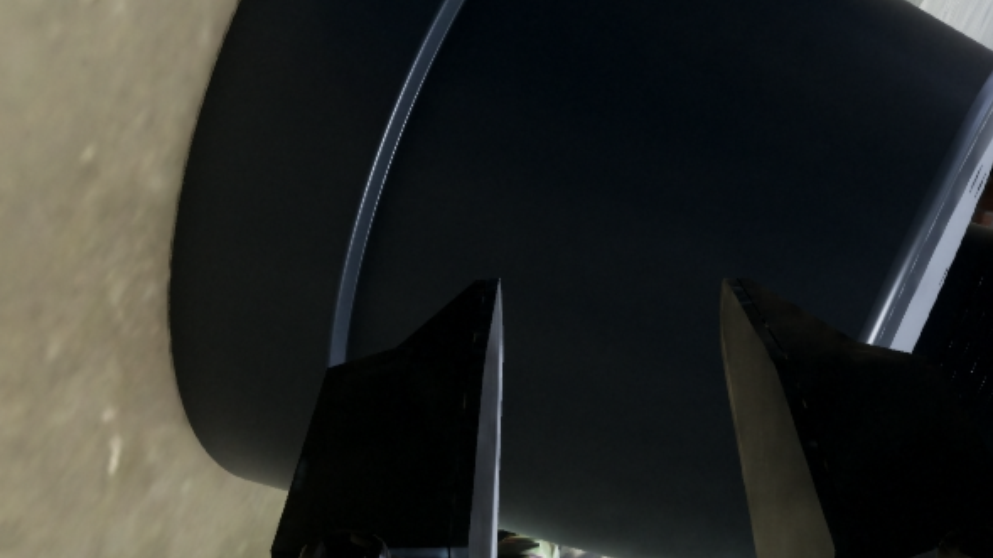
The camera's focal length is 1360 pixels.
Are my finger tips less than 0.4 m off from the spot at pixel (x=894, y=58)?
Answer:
Yes
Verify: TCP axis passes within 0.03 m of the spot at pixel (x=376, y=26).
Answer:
No
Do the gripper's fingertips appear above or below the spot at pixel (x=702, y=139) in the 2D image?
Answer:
In the 2D image, the gripper's fingertips are below the spot at pixel (x=702, y=139).
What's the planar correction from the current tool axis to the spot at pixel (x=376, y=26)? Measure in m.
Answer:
The sideways and vertical offset from the gripper's axis to the spot at pixel (x=376, y=26) is 0.044 m left and 0.012 m down.
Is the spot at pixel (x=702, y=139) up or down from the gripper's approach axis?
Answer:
For pointing at the spot at pixel (x=702, y=139), the required vertical shift in the end effector's frame is down.
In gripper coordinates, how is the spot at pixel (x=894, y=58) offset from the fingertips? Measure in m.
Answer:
The gripper should go 0.074 m right, 0.021 m down and 0.189 m forward.
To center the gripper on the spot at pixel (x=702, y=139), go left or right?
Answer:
It's right for the spot at pixel (x=702, y=139).
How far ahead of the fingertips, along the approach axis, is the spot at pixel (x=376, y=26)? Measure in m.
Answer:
0.177 m along the approach axis.
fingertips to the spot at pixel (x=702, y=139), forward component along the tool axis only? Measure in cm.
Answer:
Around 16.6 cm forward.
